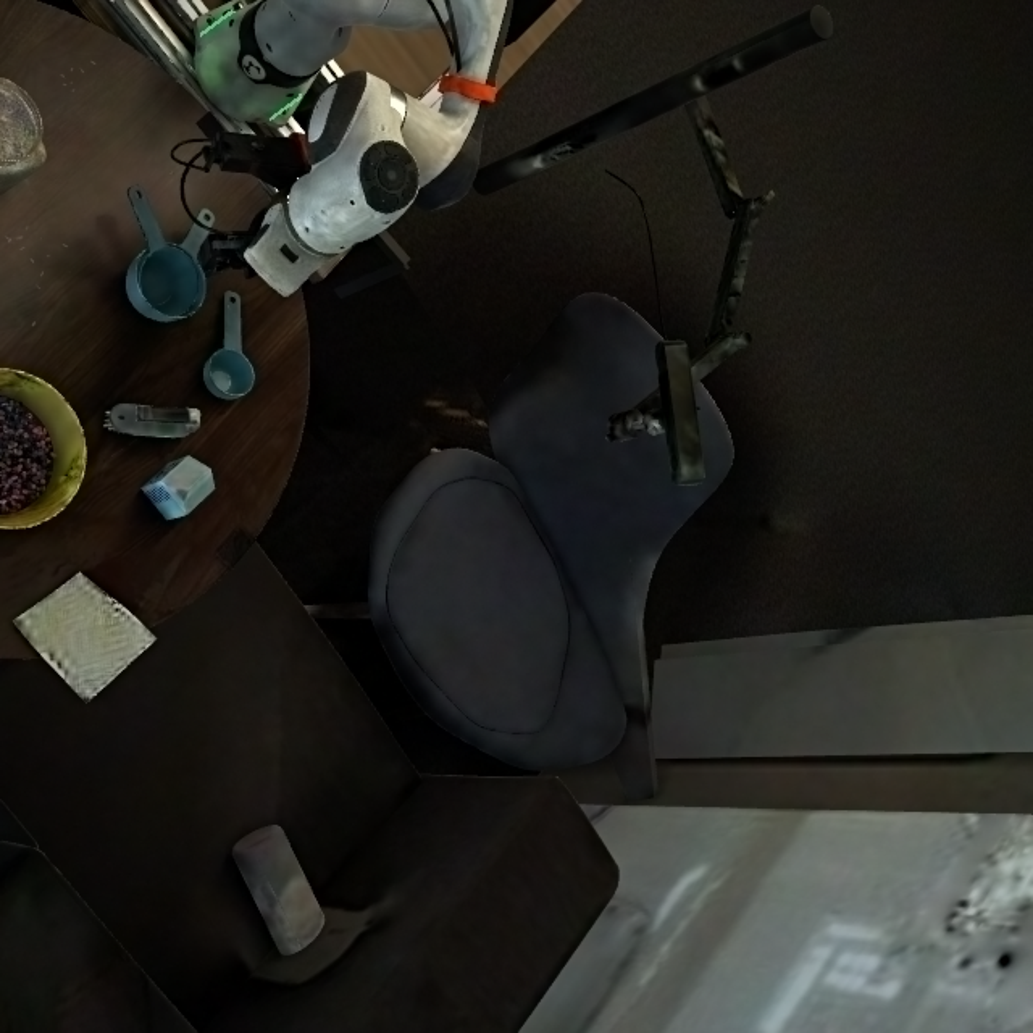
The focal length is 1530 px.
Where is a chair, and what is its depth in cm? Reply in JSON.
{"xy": [536, 573], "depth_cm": 293.4}
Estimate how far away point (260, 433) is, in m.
1.900
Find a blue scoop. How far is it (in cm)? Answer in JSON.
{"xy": [175, 276], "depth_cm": 182.8}
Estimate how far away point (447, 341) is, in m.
3.489
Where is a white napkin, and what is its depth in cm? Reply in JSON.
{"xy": [79, 638], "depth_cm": 171.9}
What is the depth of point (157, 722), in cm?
251.7
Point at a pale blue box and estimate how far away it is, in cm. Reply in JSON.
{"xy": [183, 485], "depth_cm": 174.6}
